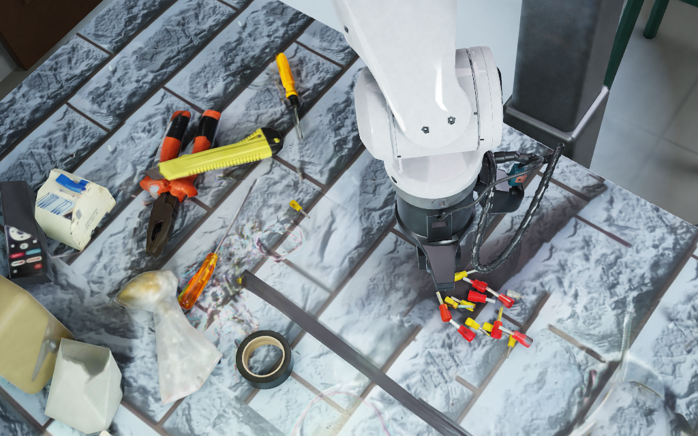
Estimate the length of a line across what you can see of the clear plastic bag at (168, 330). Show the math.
Actual span ~ 14.2 cm
Edges: (142, 272), (196, 390)
Apparent span = sqrt((196 - 142)**2 + (390 - 272)**2) = 130 px
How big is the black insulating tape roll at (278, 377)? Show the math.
Actual span ~ 6.0 cm
Edges: (249, 335), (281, 383)
Apparent span = sqrt((281 - 249)**2 + (383 - 335)**2) = 58 px
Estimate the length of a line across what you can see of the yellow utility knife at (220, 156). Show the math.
Actual span ~ 15.9 cm
Edges: (152, 180), (282, 136)
Apparent span = sqrt((282 - 152)**2 + (180 - 136)**2) = 137 px
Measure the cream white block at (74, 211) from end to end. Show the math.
Actual span ~ 7.7 cm
Edges: (37, 195), (99, 222)
Apparent span = sqrt((99 - 37)**2 + (222 - 195)**2) = 68 px
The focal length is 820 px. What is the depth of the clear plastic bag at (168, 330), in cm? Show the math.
Distance = focal length * actual span / apparent span = 820 * 14.2 / 130 = 89.6 cm
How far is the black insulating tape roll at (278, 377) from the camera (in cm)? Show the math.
Distance = focal length * actual span / apparent span = 820 * 6.0 / 58 = 84.8 cm
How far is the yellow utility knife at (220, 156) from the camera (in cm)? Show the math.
Distance = focal length * actual span / apparent span = 820 * 15.9 / 137 = 95.2 cm
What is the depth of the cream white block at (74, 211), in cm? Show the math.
Distance = focal length * actual span / apparent span = 820 * 7.7 / 68 = 92.9 cm
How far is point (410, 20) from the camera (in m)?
0.542
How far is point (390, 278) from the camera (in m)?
0.876
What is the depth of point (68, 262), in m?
0.930
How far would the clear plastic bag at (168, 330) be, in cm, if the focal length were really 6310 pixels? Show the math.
Distance = focal length * actual span / apparent span = 6310 * 14.2 / 130 = 689.2 cm
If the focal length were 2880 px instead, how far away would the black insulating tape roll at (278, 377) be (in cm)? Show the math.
Distance = focal length * actual span / apparent span = 2880 * 6.0 / 58 = 297.9 cm
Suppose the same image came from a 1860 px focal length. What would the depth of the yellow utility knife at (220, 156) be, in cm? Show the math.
Distance = focal length * actual span / apparent span = 1860 * 15.9 / 137 = 215.9 cm
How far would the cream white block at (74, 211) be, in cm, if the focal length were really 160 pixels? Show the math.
Distance = focal length * actual span / apparent span = 160 * 7.7 / 68 = 18.1 cm
